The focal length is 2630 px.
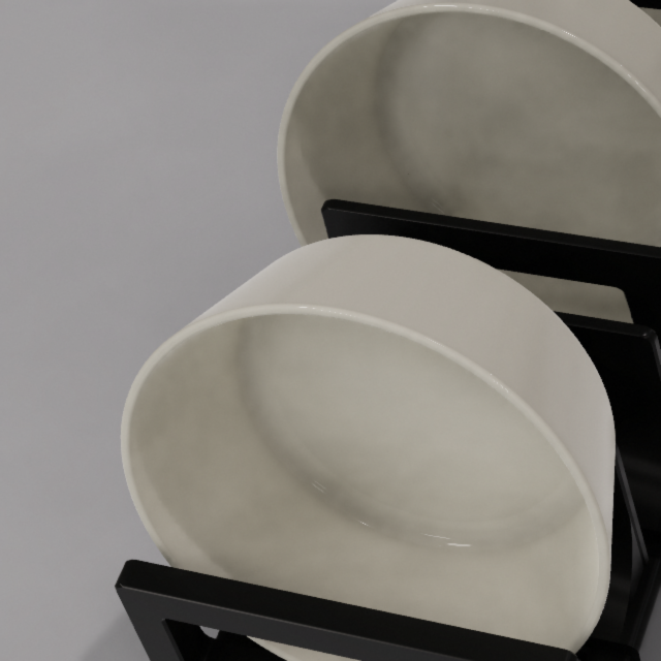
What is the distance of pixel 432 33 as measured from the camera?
68.7 centimetres

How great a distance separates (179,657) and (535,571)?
0.286ft

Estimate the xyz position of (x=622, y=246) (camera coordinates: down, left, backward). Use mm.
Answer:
(-20, -71, -638)

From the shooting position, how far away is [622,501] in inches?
24.36

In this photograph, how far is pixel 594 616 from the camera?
57.4cm

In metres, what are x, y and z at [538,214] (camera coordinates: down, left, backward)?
(-0.031, -0.056, -0.709)

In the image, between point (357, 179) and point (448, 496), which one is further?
point (357, 179)

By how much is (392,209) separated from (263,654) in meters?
0.116

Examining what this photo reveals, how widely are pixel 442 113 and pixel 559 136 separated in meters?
0.032

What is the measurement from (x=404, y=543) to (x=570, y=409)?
0.093 metres

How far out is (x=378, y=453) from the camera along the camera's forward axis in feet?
2.061

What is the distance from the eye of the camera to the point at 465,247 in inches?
25.92

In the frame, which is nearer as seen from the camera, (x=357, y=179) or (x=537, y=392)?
(x=537, y=392)

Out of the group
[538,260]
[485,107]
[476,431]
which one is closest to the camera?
[476,431]

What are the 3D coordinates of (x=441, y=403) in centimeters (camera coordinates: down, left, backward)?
(1.7, -2.6, -61.1)

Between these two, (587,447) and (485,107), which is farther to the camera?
(485,107)

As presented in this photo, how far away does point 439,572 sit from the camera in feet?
2.073

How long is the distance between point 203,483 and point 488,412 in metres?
0.070

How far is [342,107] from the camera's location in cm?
69.0

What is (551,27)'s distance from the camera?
622 millimetres

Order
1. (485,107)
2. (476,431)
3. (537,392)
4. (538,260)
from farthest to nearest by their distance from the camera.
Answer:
1. (485,107)
2. (538,260)
3. (476,431)
4. (537,392)

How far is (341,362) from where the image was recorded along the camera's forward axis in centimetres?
61.4

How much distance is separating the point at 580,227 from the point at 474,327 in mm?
160
